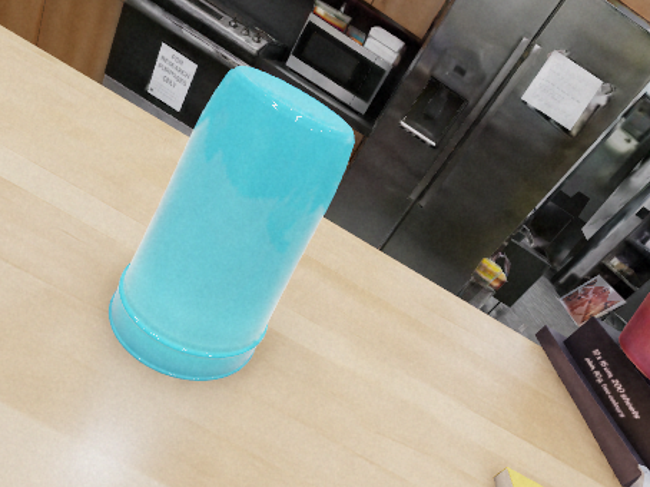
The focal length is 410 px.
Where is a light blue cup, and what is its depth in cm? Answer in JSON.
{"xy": [231, 172], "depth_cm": 13.6}
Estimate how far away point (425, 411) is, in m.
0.243
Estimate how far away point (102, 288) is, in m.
0.192
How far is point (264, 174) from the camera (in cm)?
13.5
